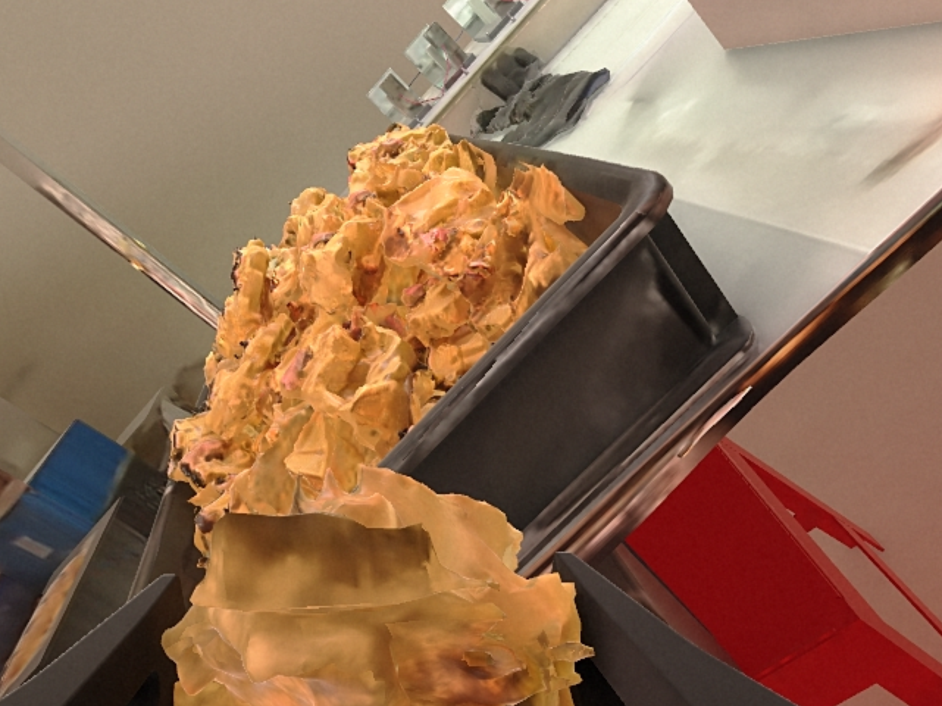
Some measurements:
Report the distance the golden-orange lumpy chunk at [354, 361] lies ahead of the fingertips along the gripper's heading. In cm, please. 31
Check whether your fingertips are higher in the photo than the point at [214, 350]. no
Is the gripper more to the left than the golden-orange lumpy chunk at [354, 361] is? no
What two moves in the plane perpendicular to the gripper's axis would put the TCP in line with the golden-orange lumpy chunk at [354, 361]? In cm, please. left 1 and down 10
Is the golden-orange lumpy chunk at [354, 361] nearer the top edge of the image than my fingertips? yes
